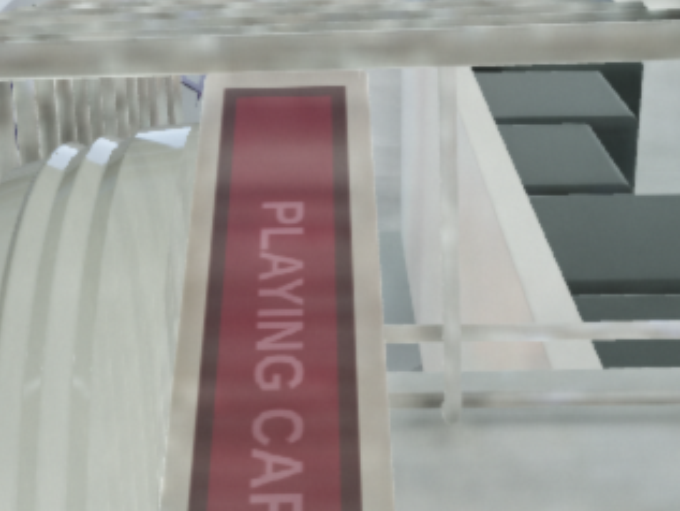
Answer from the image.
farther target (point (412, 299), point (290, 256)) ... Point (412, 299).
depth of point (468, 419) ... 39.1 centimeters.
point (601, 357) depth value ... 63.6 centimeters.
estimated depth of point (518, 258) ... 69.0 centimeters.
